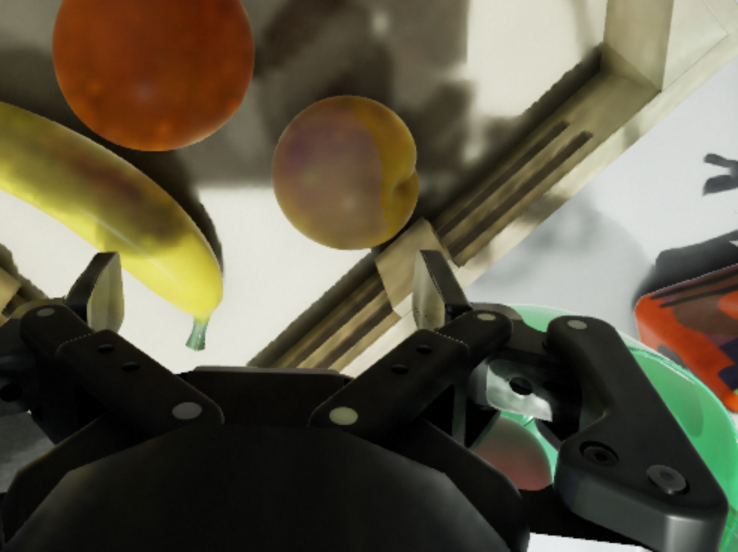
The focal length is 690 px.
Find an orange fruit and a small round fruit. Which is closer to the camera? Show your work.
Orange fruit: at (192, 60), depth ≈ 22.5 cm
Small round fruit: at (358, 144), depth ≈ 25.2 cm
Compare the depths: 22.5 < 25.2
Answer: orange fruit
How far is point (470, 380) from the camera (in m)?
0.157
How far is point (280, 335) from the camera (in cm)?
33.1
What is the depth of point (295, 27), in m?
0.287
